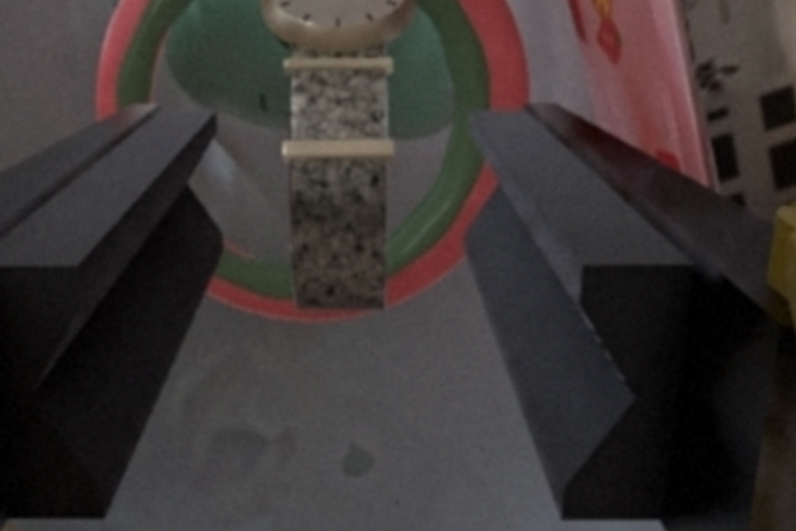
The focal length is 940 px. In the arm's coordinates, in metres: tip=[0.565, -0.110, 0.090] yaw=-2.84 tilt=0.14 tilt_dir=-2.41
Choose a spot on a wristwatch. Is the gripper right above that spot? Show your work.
Wristwatch: at (348, 170)
Where the gripper would land: (327, 158)
Gap right in the picture ≈ 0.004 m
Gap up in the picture ≈ -0.002 m
Picture right, in the arm's axes = (cos(yaw), sin(yaw)) = (cos(-2.84), sin(-2.84)) = (-0.955, -0.297)
Picture up, in the arm's axes = (-sin(yaw), cos(yaw)) = (0.297, -0.955)
Move = gap right * picture right + gap up * picture up = 0.004 * (-0.955, -0.297) + (-0.002) * (0.297, -0.955) = (-0.004, 0.001) m
Goal = tip + move = (0.565, -0.110) + (-0.004, 0.001) = (0.561, -0.109) m
Length of the move = sqrt((-0.004)^2 + 0.001^2) = 0.004 m
Lined up (within 0.02 m)? 0.004 < 0.02, so yes
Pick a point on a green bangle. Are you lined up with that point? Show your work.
Green bangle: at (133, 81)
Where the gripper would land: (327, 158)
Gap right in the picture ≈ -0.031 m
Gap up in the picture ≈ 0.012 m
Picture right, in the arm's axes = (cos(yaw), sin(yaw)) = (cos(-2.84), sin(-2.84)) = (-0.955, -0.297)
Picture up, in the arm's axes = (-sin(yaw), cos(yaw)) = (0.297, -0.955)
Move = gap right * picture right + gap up * picture up = -0.031 * (-0.955, -0.297) + 0.012 * (0.297, -0.955) = (0.033, -0.002) m
Goal = tip + move = (0.565, -0.110) + (0.033, -0.002) = (0.598, -0.112) m
Length of the move = sqrt(0.033^2 + (-0.002)^2) = 0.033 m
Lined up (within 0.02 m)? 0.033 >= 0.02, so no
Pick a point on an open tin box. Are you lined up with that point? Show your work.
Open tin box: at (621, 11)
Where the gripper would land: (327, 158)
Gap right in the picture ≈ 0.057 m
Gap up in the picture ≈ 0.022 m
Picture right, in the arm's axes = (cos(yaw), sin(yaw)) = (cos(-2.84), sin(-2.84)) = (-0.955, -0.297)
Picture up, in the arm's axes = (-sin(yaw), cos(yaw)) = (0.297, -0.955)
Move = gap right * picture right + gap up * picture up = 0.057 * (-0.955, -0.297) + 0.022 * (0.297, -0.955) = (-0.048, -0.038) m
Goal = tip + move = (0.565, -0.110) + (-0.048, -0.038) = (0.517, -0.148) m
Length of the move = sqrt((-0.048)^2 + (-0.038)^2) = 0.061 m
Lined up (within 0.02 m)? 0.061 >= 0.02, so no
